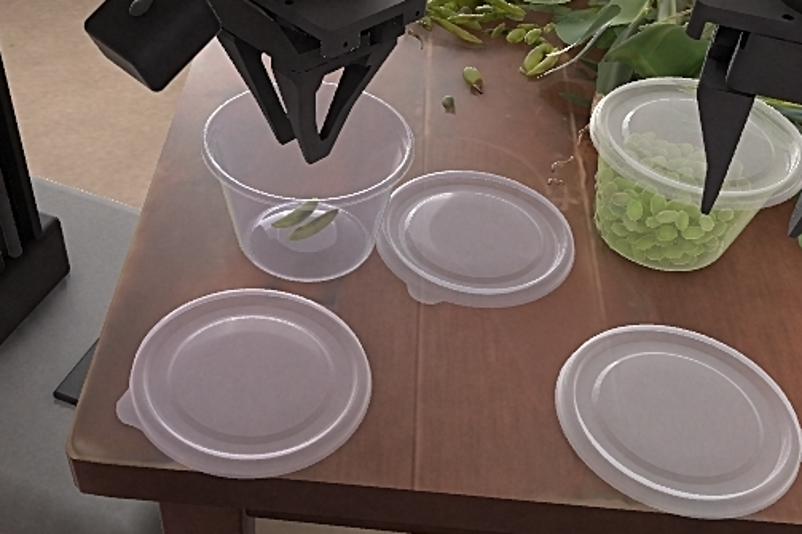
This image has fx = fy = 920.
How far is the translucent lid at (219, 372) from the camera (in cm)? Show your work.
True span ≈ 12.1 cm
Edge pixels: (142, 341), (357, 427)
Span in the image = √((357 − 142)² + (427 − 341)²) = 232 px
Distance from the camera = focal length × true span ÷ span in the image = 920 × 12.1 ÷ 232 = 48.0 cm
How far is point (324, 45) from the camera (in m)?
0.397
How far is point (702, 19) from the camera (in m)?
0.326
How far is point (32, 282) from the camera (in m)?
1.039
